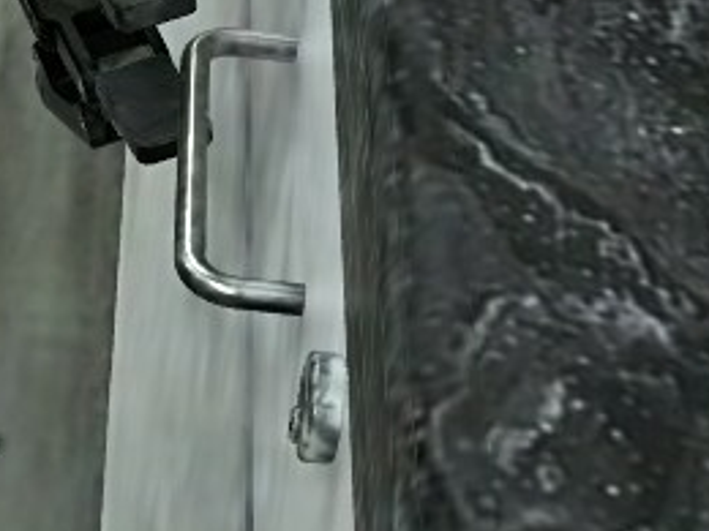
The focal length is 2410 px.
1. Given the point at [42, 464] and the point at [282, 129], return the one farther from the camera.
point at [42, 464]
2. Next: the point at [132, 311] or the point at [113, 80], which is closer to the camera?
point at [113, 80]
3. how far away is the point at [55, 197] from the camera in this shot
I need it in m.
1.75
